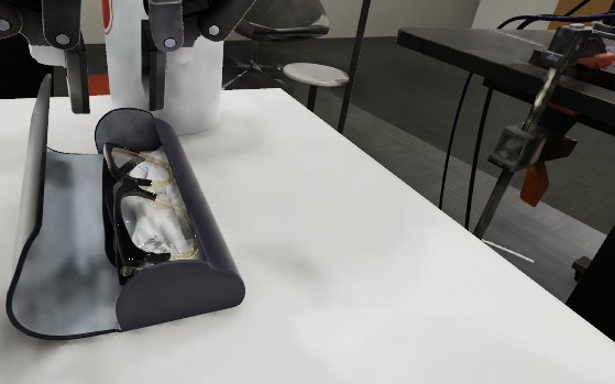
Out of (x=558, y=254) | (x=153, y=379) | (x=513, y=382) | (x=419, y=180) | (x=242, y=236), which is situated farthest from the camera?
(x=419, y=180)

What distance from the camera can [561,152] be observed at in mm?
430

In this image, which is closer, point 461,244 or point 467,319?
point 467,319

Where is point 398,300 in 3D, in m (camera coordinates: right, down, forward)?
(0.049, 0.058, 0.227)

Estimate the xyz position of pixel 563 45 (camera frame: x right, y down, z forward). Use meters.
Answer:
(0.191, -0.109, 0.322)

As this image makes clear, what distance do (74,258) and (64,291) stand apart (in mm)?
24

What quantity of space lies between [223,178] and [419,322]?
165 millimetres

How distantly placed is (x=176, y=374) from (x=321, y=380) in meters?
0.060

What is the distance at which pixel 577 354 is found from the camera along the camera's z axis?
0.702ft

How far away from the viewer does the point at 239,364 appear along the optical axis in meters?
0.179

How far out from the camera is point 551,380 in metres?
0.198

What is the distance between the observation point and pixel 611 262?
0.421 metres

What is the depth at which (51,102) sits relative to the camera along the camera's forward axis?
0.365 metres

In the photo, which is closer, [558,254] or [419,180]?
[558,254]

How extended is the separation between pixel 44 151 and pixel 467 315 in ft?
0.719

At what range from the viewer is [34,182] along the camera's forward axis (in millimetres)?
170

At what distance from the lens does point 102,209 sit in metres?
0.243
